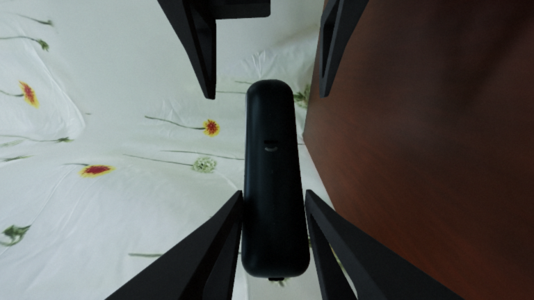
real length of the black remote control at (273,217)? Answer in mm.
about 138 mm
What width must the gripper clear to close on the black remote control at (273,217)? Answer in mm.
about 40 mm
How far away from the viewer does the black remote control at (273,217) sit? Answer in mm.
about 98 mm
